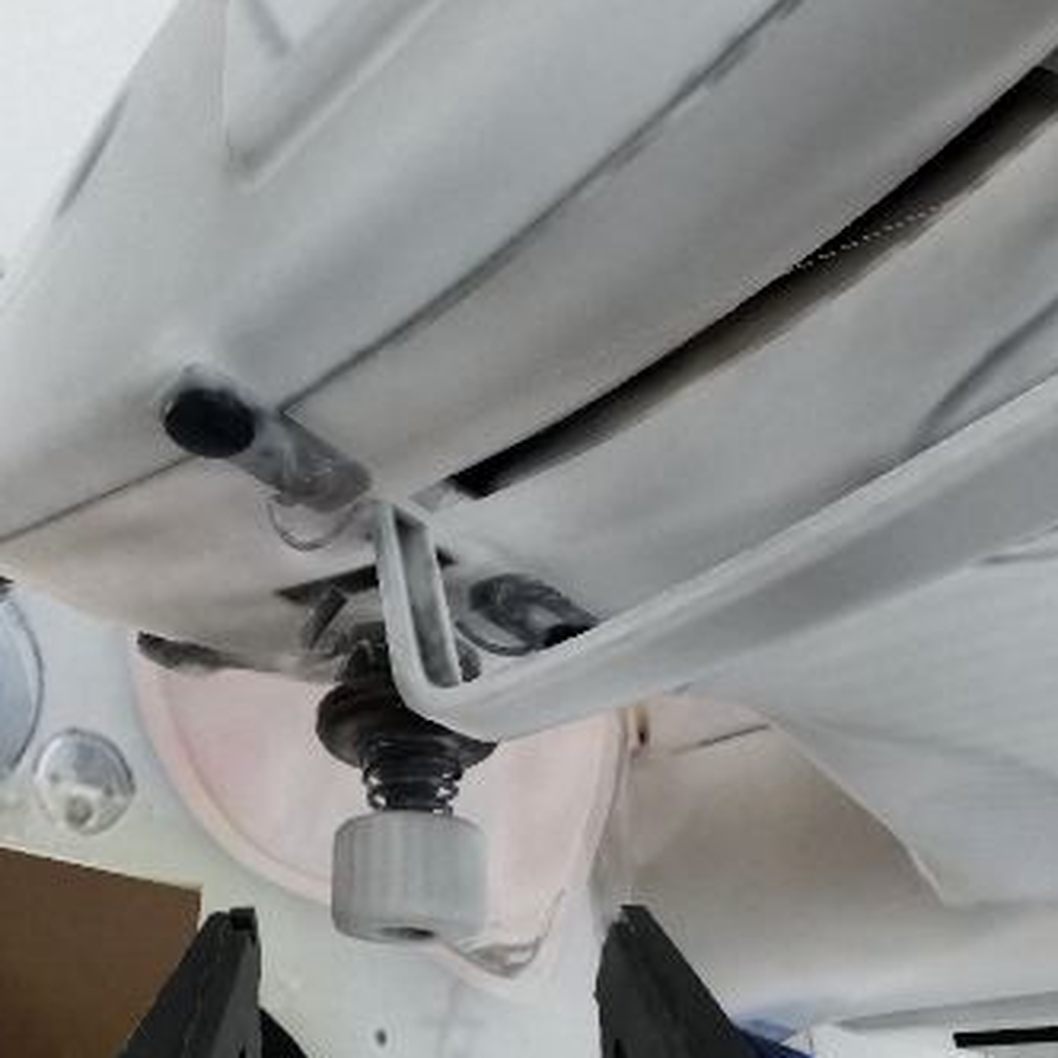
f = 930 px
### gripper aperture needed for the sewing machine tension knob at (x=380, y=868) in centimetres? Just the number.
1.8

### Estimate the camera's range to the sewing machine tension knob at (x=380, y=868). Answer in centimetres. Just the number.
10.6

